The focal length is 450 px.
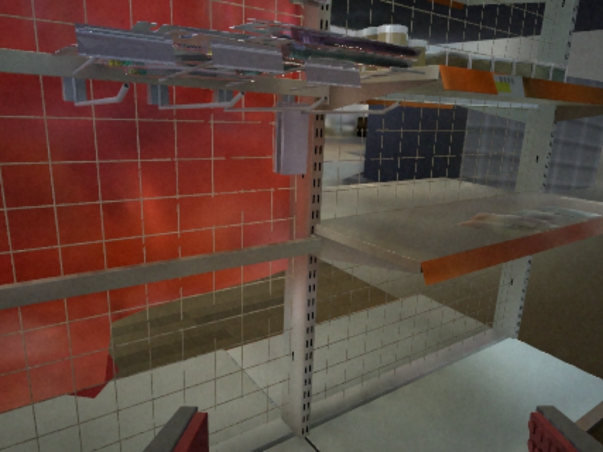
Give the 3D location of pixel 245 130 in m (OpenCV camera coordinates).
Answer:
(-0.107, -0.182, 0.865)

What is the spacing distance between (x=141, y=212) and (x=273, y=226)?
0.280 metres

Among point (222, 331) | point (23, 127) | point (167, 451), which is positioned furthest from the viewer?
point (222, 331)

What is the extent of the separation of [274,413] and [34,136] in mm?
820

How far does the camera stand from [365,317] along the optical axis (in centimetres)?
166.1

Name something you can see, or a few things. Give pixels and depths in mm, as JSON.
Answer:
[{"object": "bags", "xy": [472, 223], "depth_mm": 933}, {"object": "purple toothbrush packet", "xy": [300, 34], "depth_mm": 445}, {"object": "flat bag", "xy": [533, 223], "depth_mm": 926}]

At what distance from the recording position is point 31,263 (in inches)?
28.62

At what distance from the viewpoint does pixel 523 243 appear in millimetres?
847

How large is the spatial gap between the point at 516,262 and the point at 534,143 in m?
0.397

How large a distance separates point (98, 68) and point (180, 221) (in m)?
0.309

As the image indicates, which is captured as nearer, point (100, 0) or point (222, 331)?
point (100, 0)

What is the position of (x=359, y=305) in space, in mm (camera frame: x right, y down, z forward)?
(269, 370, 2067)

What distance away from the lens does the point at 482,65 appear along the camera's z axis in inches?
39.18

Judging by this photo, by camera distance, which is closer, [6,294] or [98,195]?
[6,294]

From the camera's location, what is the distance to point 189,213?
33.35 inches

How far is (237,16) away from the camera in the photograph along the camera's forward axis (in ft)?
2.614

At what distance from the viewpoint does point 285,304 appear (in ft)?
3.235

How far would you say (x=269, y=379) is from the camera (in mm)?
1272
